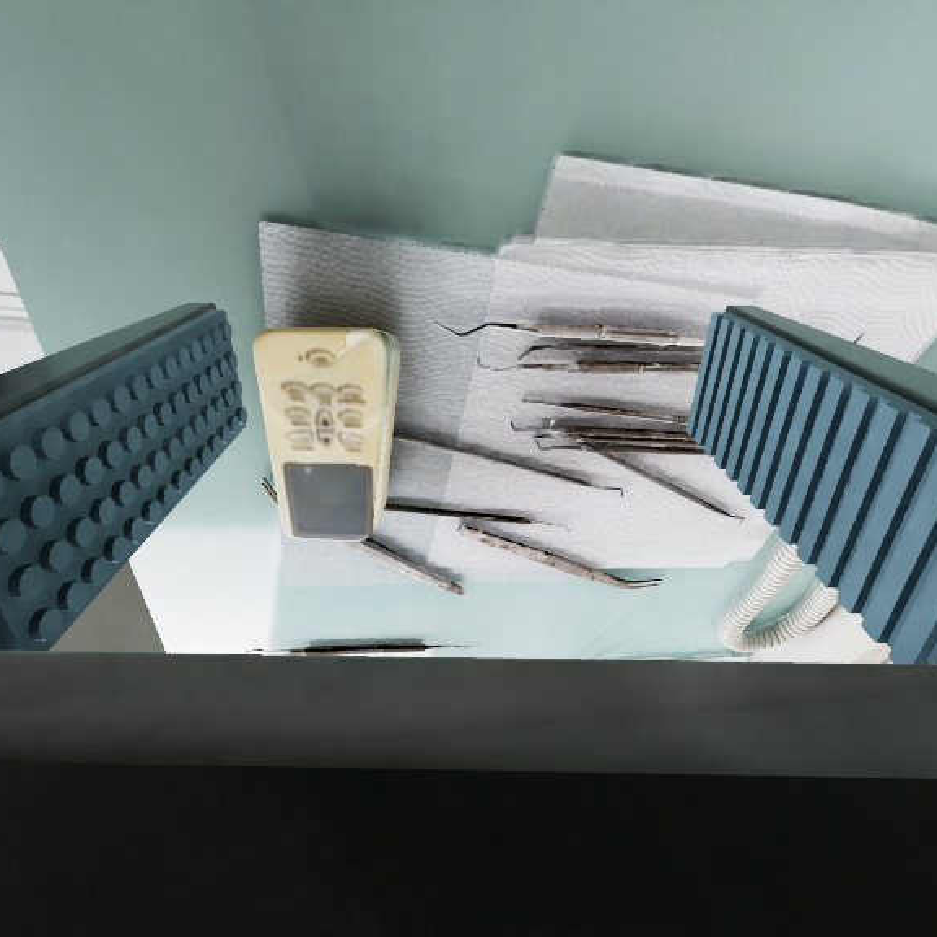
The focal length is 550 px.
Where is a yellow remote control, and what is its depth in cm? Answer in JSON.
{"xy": [318, 412], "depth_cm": 21.6}
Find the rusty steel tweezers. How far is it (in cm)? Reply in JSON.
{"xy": [596, 575], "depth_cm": 36.6}
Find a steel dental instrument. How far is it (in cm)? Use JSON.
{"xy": [627, 366], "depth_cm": 24.1}
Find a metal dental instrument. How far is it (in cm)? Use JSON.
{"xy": [467, 454], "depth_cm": 27.2}
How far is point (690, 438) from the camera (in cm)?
28.2
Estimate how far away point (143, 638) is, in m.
1.372
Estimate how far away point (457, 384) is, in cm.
24.5
